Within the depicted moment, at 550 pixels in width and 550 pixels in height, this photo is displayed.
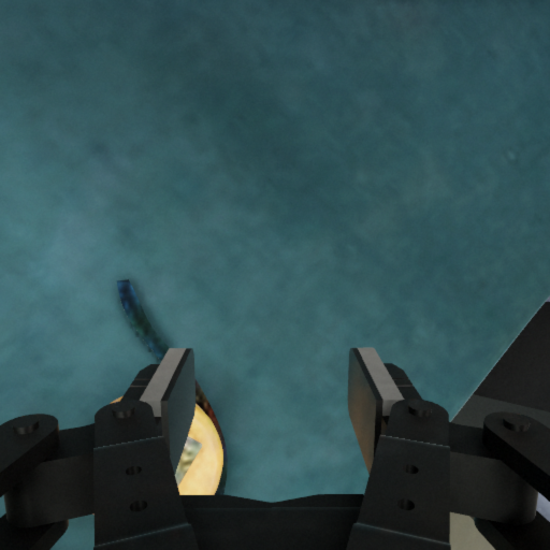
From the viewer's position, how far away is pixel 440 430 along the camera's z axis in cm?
10.3

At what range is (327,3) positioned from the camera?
300 mm

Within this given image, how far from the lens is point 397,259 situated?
30.3 centimetres

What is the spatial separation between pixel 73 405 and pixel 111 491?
185 mm

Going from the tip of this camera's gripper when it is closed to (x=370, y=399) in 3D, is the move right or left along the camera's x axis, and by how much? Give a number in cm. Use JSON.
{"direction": "right", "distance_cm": 2.4}

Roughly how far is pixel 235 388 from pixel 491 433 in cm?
18.0

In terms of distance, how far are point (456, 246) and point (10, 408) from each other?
0.262 meters

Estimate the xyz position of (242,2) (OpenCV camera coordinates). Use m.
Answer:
(-0.018, -0.152, 0.284)

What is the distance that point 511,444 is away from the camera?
0.098m

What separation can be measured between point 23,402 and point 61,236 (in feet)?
0.262

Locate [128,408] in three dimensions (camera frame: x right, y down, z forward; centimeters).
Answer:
(-3.1, 2.9, 10.8)

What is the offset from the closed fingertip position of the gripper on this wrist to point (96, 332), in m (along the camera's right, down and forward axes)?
(-0.087, -0.004, 0.097)

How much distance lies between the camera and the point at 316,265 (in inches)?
11.30

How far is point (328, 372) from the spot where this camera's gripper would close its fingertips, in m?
0.139

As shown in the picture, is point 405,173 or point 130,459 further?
point 405,173

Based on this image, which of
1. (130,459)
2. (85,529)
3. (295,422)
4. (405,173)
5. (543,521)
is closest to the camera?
(130,459)

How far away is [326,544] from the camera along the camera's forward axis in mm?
74

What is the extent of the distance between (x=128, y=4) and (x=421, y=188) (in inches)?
7.63

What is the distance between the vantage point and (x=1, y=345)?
23.6 cm

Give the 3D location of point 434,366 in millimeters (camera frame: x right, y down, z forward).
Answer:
(96, 55, 306)

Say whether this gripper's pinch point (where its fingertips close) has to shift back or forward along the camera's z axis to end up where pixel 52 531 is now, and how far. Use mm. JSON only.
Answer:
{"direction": "back", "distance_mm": 48}

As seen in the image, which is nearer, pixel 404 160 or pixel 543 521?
pixel 543 521

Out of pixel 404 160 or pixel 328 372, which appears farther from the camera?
pixel 404 160

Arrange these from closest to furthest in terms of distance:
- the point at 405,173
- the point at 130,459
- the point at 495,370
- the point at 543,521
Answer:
1. the point at 130,459
2. the point at 543,521
3. the point at 405,173
4. the point at 495,370

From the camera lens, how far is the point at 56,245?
0.808ft

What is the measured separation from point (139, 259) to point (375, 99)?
0.169m

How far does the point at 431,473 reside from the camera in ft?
0.263
